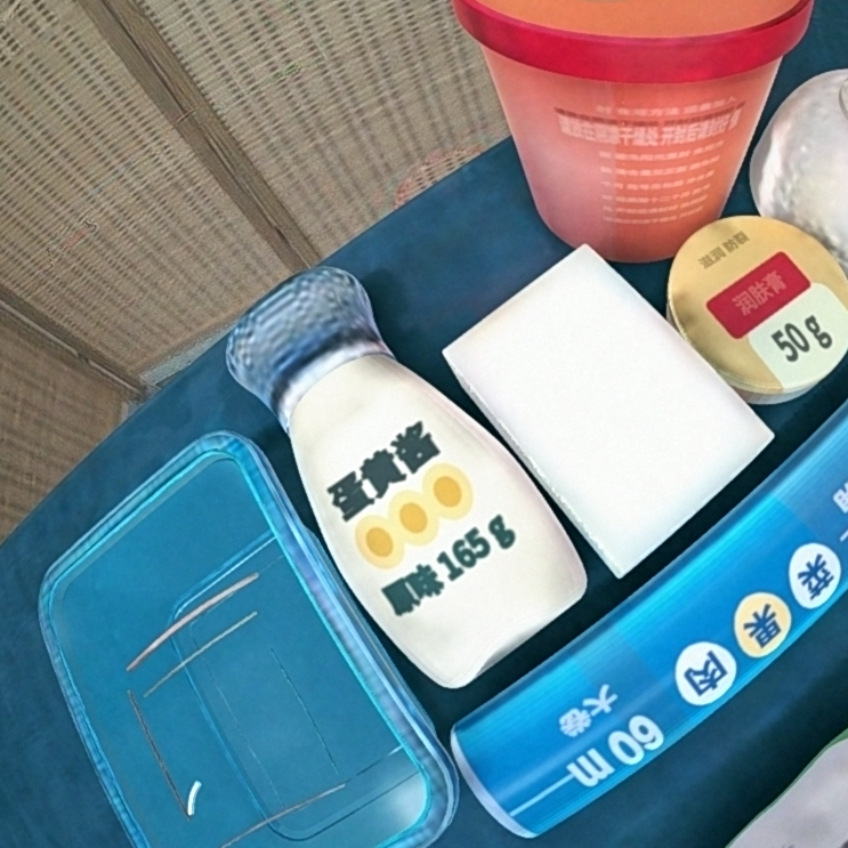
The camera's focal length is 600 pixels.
Q: Find the true width of the white mayonnaise bottle at (441, 578).
A) 6.3 centimeters B) 4.3 centimeters
A: A
Q: Work out how far the plastic wrap roll box at (723, 575) is from the white mayonnaise bottle at (441, 578).
A) 4.0 centimeters B) 1.1 centimeters C) 2.1 centimeters D) 7.8 centimeters
A: D
Q: How wide does the white rectangular box at (583, 334) measure?
A) 6.6 centimeters B) 4.0 centimeters C) 10.9 centimeters D) 2.4 centimeters
A: A
Q: the depth at the white rectangular box at (583, 334)?
A) 19.3 centimeters B) 4.4 centimeters C) 9.2 centimeters
A: A
